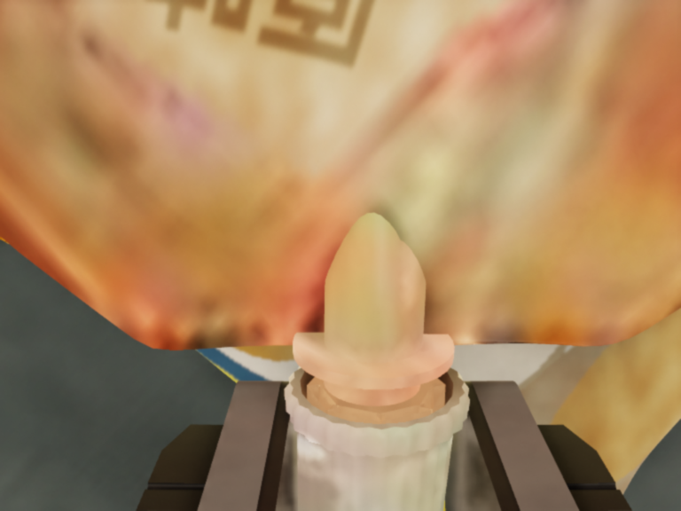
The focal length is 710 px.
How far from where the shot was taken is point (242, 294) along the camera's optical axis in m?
0.07

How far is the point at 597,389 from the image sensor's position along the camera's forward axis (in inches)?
4.32

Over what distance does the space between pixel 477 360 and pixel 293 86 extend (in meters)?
0.06

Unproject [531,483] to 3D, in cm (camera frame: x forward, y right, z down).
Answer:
(6.3, 1.7, 2.0)

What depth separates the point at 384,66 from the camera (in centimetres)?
6.1

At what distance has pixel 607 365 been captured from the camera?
0.352 ft

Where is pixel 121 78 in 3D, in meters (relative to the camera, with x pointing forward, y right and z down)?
(0.064, -0.020, -0.016)

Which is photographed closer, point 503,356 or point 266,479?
point 266,479

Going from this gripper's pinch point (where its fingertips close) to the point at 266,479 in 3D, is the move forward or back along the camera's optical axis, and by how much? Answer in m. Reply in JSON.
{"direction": "back", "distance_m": 0.017}

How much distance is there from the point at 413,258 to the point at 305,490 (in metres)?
0.03

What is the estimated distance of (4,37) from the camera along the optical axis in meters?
0.07

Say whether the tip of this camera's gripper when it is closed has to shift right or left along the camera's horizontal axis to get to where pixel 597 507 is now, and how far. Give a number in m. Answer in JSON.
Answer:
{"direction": "right", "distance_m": 0.020}

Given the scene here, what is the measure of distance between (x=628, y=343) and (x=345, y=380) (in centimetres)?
5.7

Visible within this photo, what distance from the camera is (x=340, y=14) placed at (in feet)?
0.19

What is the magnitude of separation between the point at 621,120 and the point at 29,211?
57 mm

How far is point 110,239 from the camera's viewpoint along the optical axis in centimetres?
7.3

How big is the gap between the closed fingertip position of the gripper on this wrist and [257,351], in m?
0.05

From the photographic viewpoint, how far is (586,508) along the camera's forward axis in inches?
2.60

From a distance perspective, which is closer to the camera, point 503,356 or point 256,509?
point 256,509

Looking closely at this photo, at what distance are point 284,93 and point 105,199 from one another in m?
0.02

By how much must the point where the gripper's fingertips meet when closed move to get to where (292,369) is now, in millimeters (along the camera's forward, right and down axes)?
(45, -13, -6)

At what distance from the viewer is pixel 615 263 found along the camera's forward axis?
2.81 inches

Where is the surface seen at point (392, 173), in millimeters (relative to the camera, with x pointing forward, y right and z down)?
(65, 5, -8)
